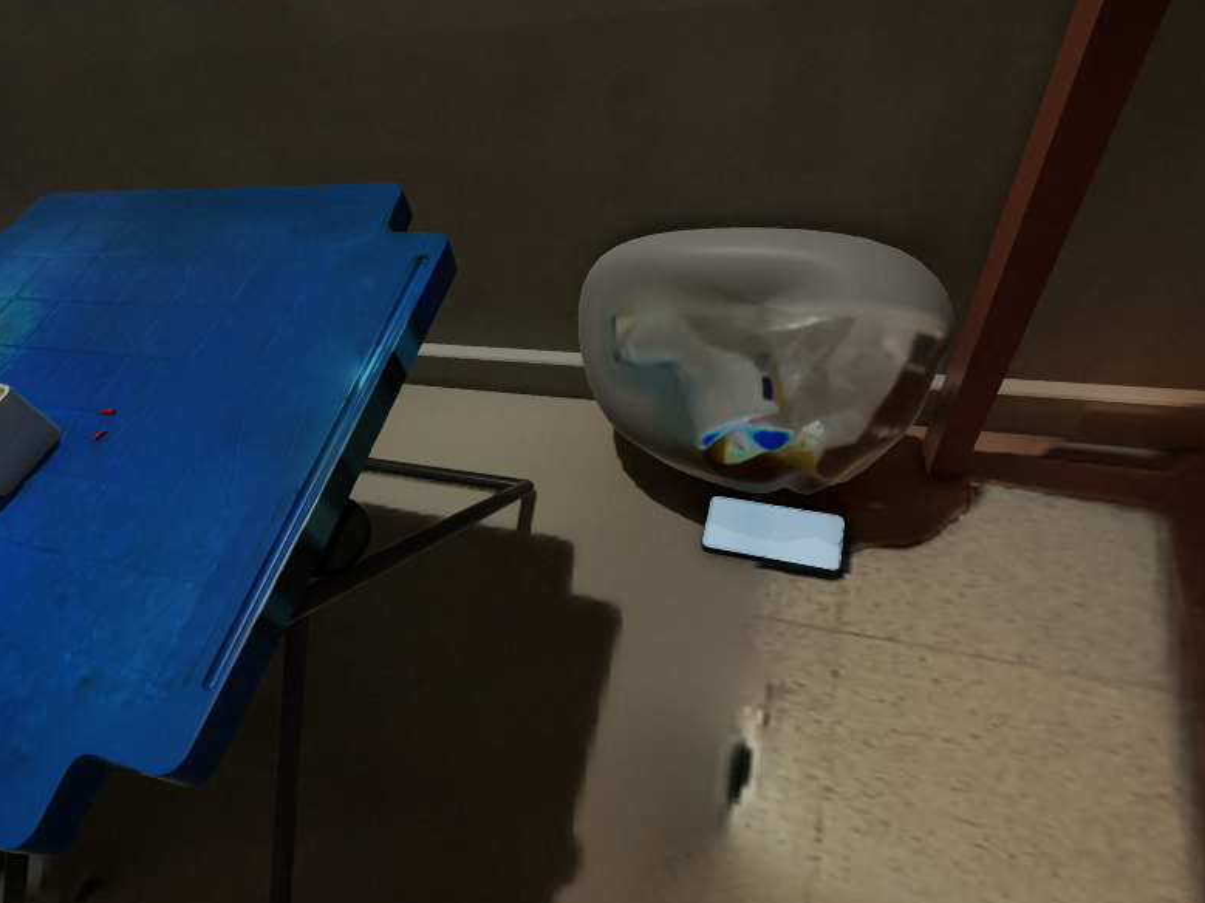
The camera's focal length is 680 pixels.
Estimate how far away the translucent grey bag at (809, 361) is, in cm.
68.4
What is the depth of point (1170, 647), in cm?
68.4
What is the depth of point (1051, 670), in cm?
69.4
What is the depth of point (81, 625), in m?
0.37
